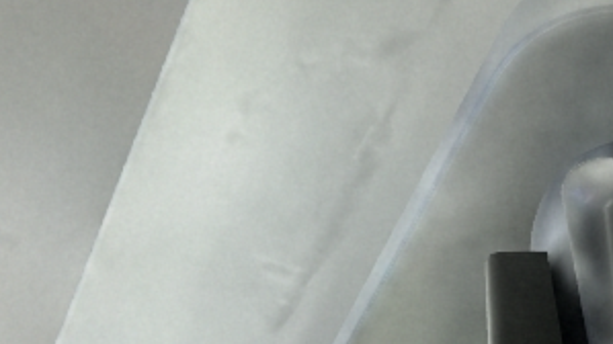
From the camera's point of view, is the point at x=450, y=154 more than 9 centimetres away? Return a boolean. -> True
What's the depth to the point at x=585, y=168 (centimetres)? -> The point at x=585, y=168 sits about 13 centimetres away.
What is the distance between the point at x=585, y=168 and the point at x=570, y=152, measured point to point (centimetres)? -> About 5 centimetres, straight-line.
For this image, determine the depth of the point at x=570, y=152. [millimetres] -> 176 millimetres or so.
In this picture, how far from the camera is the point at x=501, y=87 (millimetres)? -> 174 millimetres or so.
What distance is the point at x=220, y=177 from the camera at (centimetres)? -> Its depth is about 21 centimetres.
